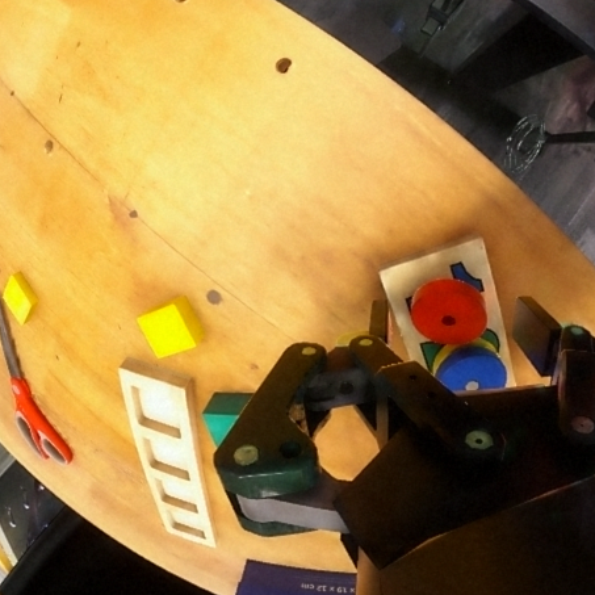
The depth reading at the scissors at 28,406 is 0.30 metres.
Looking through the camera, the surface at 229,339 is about 0.22 metres away.
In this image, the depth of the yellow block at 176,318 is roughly 0.20 metres.
